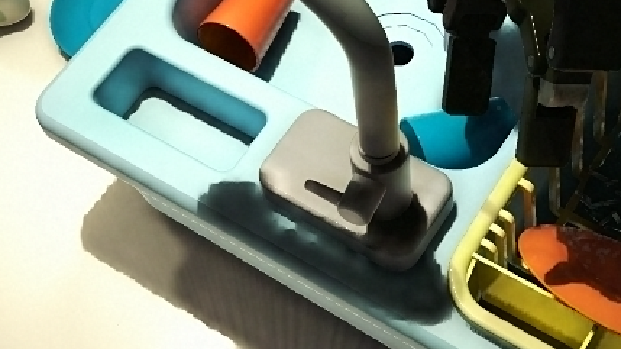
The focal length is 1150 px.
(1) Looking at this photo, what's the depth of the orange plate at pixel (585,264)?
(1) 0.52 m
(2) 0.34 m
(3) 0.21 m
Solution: (1) 0.52 m
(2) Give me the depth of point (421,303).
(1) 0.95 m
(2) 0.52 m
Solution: (2) 0.52 m
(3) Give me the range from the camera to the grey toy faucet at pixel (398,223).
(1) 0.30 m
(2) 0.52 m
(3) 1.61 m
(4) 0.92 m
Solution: (2) 0.52 m
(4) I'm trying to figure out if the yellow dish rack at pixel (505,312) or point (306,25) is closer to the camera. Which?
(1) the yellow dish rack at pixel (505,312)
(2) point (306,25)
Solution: (1) the yellow dish rack at pixel (505,312)
